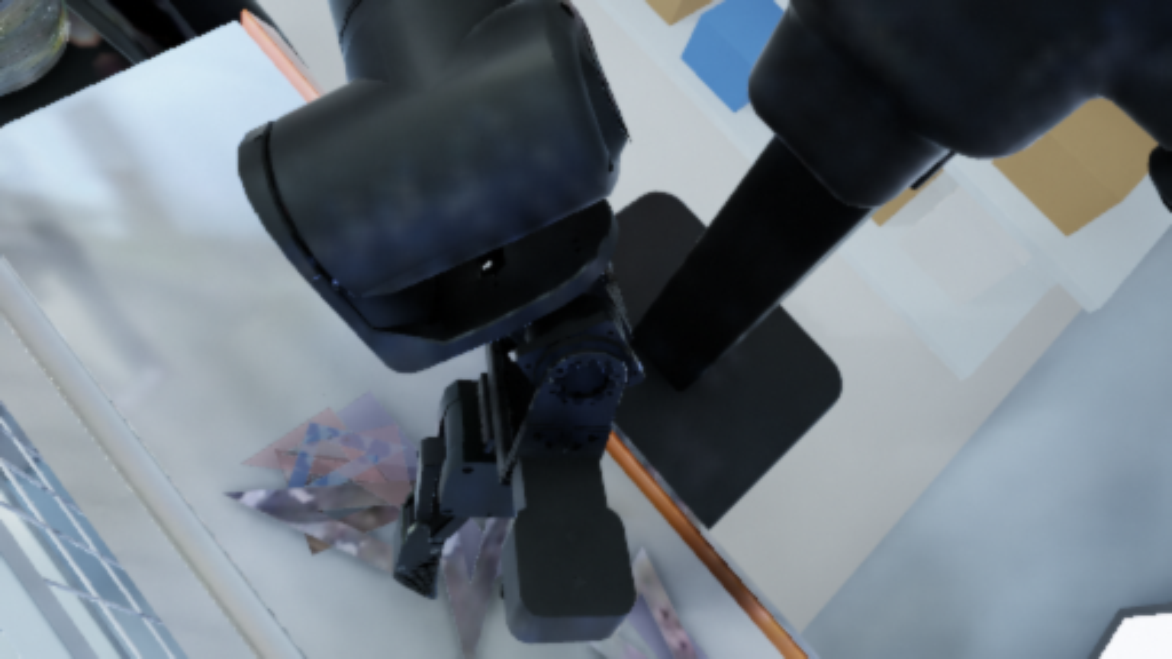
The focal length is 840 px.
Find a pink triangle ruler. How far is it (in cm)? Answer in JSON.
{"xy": [355, 461], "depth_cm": 57.7}
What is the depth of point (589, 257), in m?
0.326
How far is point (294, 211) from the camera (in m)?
0.283
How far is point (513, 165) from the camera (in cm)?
27.7
